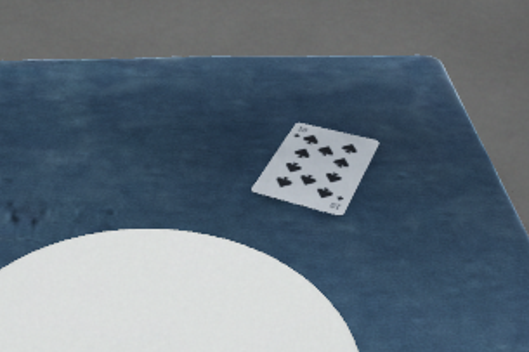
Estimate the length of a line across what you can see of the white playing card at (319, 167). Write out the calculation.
Real size ≈ 5.5 cm
Endpoints: (274, 155), (360, 179)
Apparent size = √((360 − 274)² + (179 − 155)²) = 89 px
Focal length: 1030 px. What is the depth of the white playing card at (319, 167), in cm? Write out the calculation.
Depth = focal length × real size ÷ apparent size = 1030 × 5.5 ÷ 89 = 63.7 cm
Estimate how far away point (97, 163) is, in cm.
63.0
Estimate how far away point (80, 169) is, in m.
0.625
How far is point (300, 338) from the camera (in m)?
0.129
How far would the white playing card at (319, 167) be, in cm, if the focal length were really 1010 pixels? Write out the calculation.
Depth = focal length × real size ÷ apparent size = 1010 × 5.5 ÷ 89 = 62.4 cm
